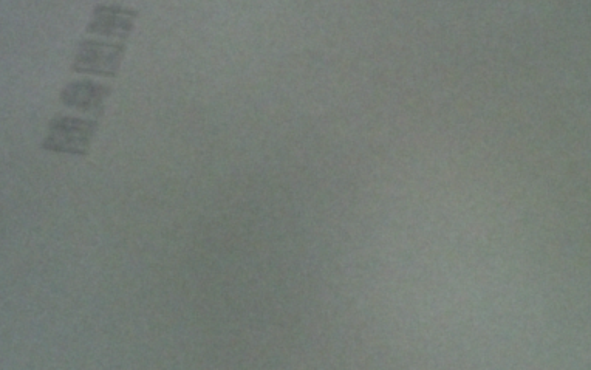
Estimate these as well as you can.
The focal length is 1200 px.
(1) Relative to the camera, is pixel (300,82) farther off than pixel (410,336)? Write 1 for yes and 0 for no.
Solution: 1
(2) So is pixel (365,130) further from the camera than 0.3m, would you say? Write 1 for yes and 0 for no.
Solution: 0
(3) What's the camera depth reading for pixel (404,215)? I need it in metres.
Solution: The distance from the camera to pixel (404,215) is 0.167m.
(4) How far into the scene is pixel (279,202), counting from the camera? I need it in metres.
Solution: Pixel (279,202) appears at a camera distance of 0.168m.
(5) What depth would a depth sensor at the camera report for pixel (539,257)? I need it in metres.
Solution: The camera sees pixel (539,257) at a depth of 0.162m.
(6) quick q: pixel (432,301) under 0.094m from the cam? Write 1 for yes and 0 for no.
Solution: 0
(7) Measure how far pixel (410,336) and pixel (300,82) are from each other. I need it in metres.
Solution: The Euclidean distance from pixel (410,336) to pixel (300,82) measures 0.045m.
